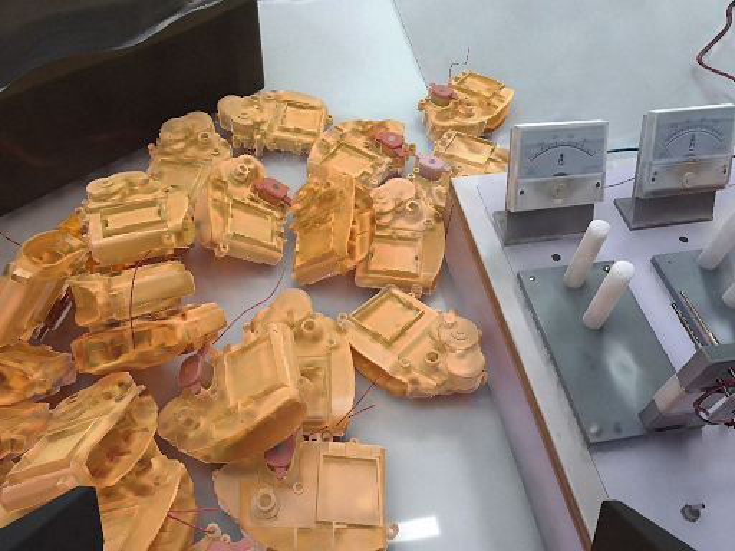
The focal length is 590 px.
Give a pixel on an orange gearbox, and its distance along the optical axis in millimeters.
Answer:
[223, 406], 352 millimeters

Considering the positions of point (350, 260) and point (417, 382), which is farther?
point (350, 260)

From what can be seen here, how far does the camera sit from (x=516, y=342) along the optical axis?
14.45 inches

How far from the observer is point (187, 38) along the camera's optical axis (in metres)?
0.521

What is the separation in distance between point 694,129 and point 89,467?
43.0 centimetres

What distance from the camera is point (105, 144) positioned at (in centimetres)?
52.7

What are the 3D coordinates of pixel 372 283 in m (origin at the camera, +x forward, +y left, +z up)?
(0.464, -0.004, -0.006)

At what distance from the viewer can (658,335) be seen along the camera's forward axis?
37.3 centimetres

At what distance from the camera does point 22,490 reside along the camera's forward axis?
308 millimetres

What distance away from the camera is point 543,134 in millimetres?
379

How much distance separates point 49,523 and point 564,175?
0.366m

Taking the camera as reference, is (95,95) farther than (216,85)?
No

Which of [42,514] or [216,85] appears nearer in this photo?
[42,514]

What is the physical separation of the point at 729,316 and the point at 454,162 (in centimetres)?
25.7

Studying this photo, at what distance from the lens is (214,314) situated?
0.395m

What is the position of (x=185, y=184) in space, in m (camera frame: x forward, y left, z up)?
(0.509, 0.156, 0.078)

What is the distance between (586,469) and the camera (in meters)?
0.318

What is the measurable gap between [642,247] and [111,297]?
1.162ft
